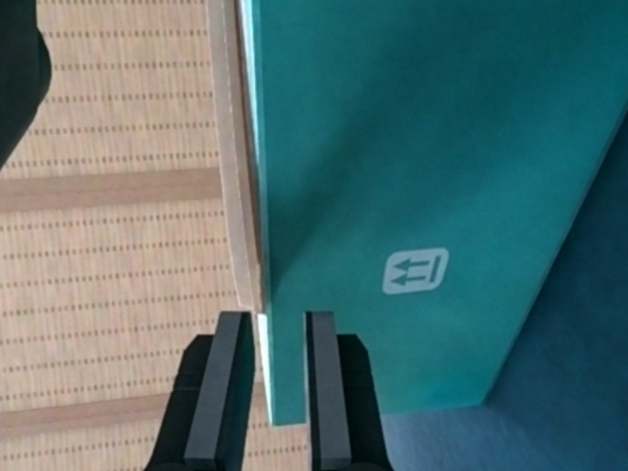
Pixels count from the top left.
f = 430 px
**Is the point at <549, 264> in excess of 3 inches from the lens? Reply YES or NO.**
YES

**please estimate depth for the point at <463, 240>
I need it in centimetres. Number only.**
13.1

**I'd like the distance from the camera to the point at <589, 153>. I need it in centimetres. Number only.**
12.0

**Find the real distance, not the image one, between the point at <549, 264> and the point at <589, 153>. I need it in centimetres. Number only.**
3.9

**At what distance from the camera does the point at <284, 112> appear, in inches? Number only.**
3.9

